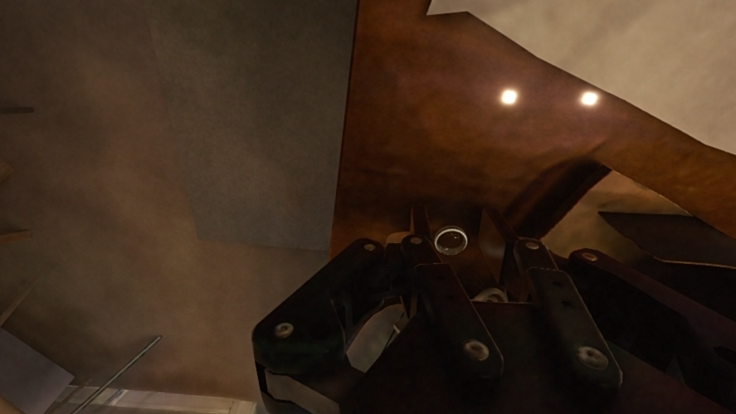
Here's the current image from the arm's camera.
camera distance the spot at (19,412) minus the spot at (294,293) ... 87.4 cm.
camera distance the clear round disc at (449,242) minus the spot at (640,307) ... 7.5 cm.
estimated depth of the spot at (325,121) ... 94.0 cm.
d(the clear round disc at (449,242), the spot at (640,307)) ... 8.6 cm.
the spot at (728,215) depth (from camera) ... 16.1 cm.
sensor-to-spot at (432,216) distance ... 17.5 cm.
range the spot at (310,380) to the spot at (294,293) ... 2.5 cm.
